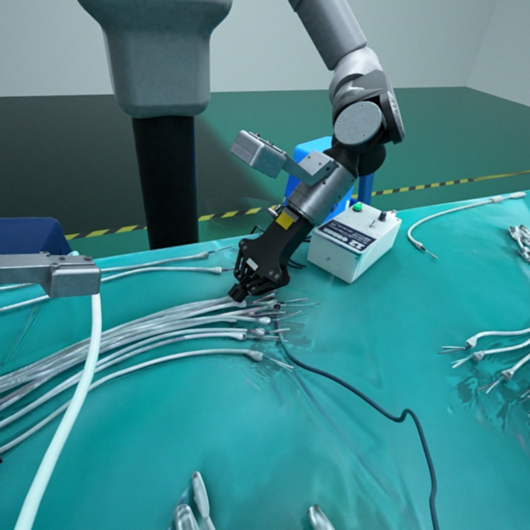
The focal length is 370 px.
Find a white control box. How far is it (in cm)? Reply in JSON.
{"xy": [356, 237], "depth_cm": 60.1}
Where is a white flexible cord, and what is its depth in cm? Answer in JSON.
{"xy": [91, 357], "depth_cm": 33.4}
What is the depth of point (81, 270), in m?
0.32
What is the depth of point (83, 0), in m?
0.56
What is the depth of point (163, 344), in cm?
47.5
